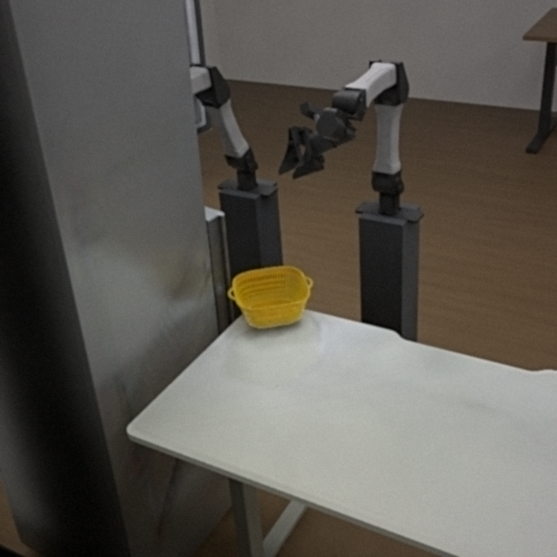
Estimate the real-world distance between the fridge door located at 216,218 and the yellow plastic basket located at 257,310. Reply in plain English. -> Straight line: 0.26 meters.
Depth reading at the fridge door located at 216,218? Reply in plain English. -> Around 2.05 meters.
distance camera the yellow plastic basket located at 257,310
Reply in plain English. -> That's 2.01 meters.
How far is point 100,481 from point 197,337? Reply in plain English. -> Best guess: 0.44 meters.
What's the camera depth reading for point 498,513? Reply in plain English. -> Maybe 1.49 meters.
In this image, is point 253,179 over 2 meters away from the camera? -> Yes
From where this photo was taken, how far away is point 90,247? Reply in plain English. -> Close to 1.65 meters.
